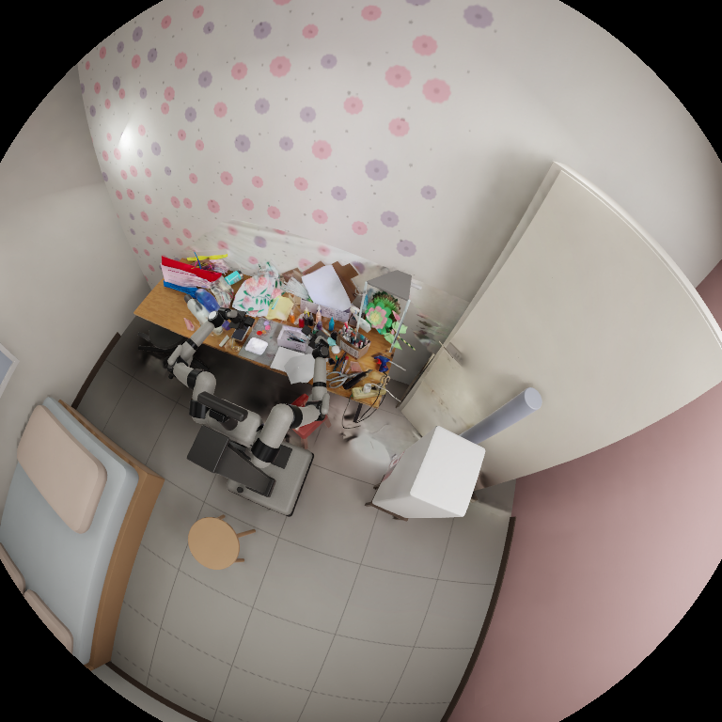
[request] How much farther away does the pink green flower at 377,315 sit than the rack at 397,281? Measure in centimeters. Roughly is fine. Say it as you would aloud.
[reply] twenty-five centimetres
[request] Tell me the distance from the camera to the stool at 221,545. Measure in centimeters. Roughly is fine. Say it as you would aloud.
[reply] one hundred twenty-one centimetres
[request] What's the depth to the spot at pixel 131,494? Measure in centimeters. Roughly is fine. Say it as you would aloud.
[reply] one hundred twenty-eight centimetres
